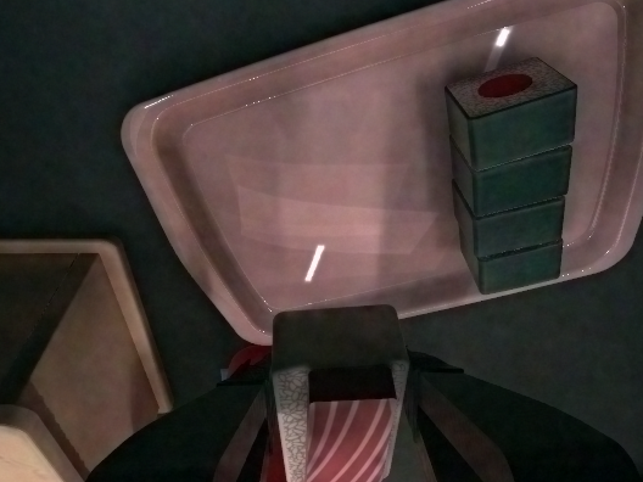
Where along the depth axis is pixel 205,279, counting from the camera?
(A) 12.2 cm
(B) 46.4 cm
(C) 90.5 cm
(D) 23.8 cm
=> (D)
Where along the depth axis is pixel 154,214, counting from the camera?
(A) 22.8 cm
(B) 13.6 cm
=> (A)
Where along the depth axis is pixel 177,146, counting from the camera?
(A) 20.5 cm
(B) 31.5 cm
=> (A)
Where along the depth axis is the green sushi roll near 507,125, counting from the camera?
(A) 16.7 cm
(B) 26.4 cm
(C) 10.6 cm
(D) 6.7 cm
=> (A)
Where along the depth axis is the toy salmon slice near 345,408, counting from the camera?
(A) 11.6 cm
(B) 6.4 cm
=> (A)
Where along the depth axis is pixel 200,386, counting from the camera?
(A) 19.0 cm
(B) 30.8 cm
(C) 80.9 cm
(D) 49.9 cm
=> (B)
